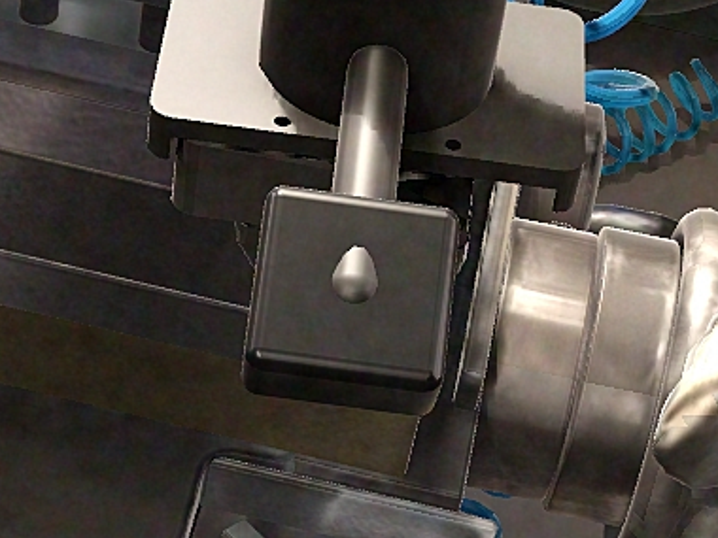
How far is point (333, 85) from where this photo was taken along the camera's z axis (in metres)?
0.55

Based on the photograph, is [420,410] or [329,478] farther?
[329,478]

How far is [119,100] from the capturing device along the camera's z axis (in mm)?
740

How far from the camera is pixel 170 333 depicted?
0.80 metres

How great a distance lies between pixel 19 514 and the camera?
2.616ft

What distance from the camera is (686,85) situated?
2.26 m

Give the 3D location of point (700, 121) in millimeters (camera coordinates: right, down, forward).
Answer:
(321, -139, 2267)

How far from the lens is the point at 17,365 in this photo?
32.73 inches

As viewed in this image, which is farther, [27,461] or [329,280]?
[27,461]

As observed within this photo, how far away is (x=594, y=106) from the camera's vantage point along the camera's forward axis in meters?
1.17

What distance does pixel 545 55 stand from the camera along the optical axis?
589mm

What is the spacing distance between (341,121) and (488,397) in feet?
1.18

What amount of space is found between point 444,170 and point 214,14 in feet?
0.24

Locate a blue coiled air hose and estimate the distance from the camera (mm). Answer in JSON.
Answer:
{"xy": [622, 85], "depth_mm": 1196}

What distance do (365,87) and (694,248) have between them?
37.5 centimetres

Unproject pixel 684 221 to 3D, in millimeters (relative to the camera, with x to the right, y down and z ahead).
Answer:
(124, -18, 919)

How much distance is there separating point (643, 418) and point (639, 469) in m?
0.02
